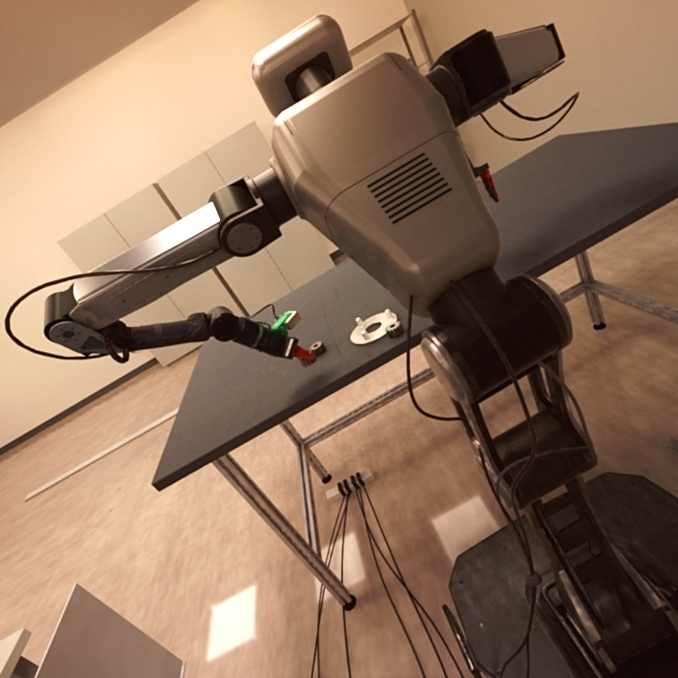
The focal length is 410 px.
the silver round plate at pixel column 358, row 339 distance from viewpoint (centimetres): 111
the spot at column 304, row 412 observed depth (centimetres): 272
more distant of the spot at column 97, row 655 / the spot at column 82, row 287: spot at column 97, row 655
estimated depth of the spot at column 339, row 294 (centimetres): 149
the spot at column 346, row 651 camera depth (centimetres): 137
